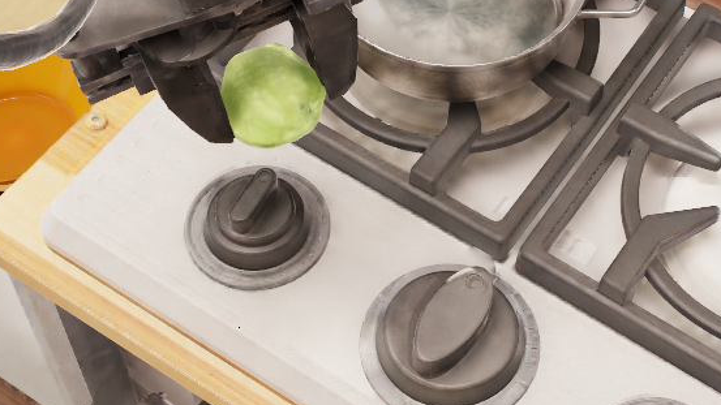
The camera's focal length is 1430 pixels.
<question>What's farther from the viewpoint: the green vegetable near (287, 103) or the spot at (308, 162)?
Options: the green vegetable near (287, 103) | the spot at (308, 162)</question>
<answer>the spot at (308, 162)</answer>
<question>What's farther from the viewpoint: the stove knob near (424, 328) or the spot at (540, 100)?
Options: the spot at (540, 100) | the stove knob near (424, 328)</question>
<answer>the spot at (540, 100)</answer>
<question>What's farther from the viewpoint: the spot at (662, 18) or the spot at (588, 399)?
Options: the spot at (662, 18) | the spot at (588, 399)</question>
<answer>the spot at (662, 18)</answer>
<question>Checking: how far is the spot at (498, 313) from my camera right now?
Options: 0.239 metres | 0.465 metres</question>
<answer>0.465 metres</answer>
